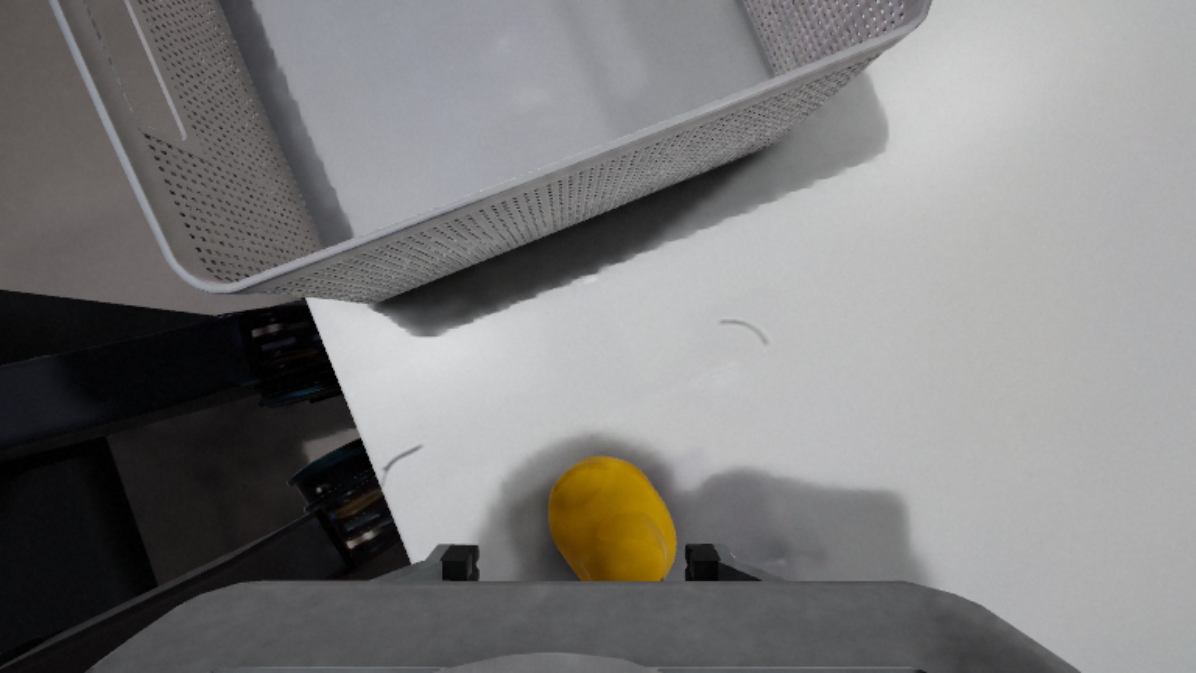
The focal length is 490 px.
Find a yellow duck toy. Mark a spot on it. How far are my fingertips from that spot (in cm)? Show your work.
Where the fingertips would meet: at (582, 562), depth ≈ 18.4 cm
Yellow duck toy: at (608, 493), depth ≈ 28.0 cm
Forward = object depth − fingertip depth = 28.0 − 18.4 = 9.6 cm
Right of the fingertips ≈ 1.2 cm
Down from the fingertips ≈ 0.5 cm
Straight-line distance = √(forward² + right² + down²) = √(9.6² + 1.2² + 0.5²) = 9.7 cm
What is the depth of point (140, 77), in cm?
106.2
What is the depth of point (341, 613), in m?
0.12
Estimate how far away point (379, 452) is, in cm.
31.2
